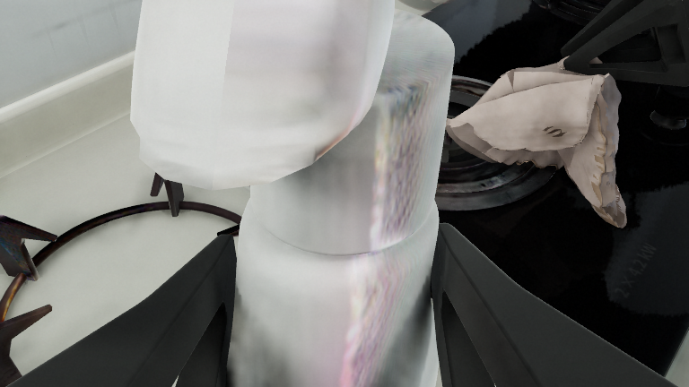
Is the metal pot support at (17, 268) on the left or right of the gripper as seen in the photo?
Left

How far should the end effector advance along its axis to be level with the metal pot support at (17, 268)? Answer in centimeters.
Approx. 21 cm

